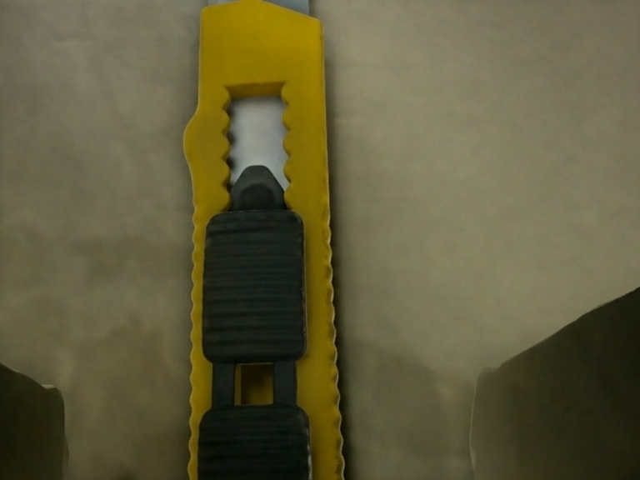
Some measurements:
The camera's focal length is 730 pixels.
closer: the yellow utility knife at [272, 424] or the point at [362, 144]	The yellow utility knife at [272, 424].
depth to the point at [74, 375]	10.9 centimetres.
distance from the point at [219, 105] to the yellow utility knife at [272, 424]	5.0 centimetres.
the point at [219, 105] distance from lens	11.4 centimetres.
